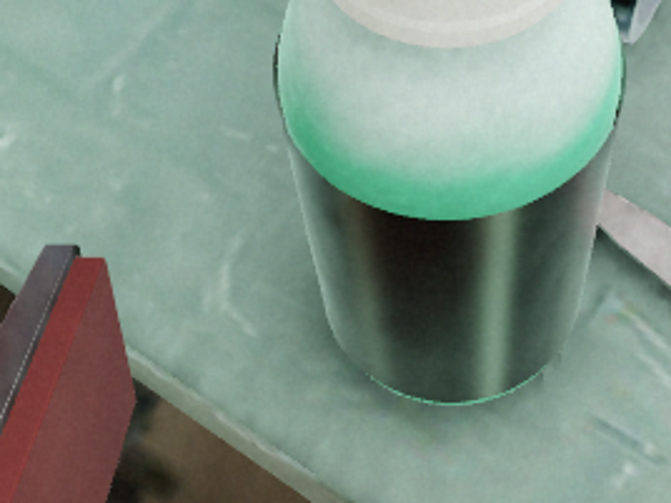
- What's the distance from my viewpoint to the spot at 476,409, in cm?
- 21.1 cm
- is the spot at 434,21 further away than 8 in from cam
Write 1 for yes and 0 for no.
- 0
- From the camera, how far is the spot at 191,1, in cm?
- 25.8 cm
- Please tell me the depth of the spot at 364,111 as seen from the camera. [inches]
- 5.4 in
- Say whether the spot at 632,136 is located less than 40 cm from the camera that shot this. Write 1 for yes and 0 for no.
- 1
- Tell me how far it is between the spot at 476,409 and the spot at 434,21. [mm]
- 102 mm
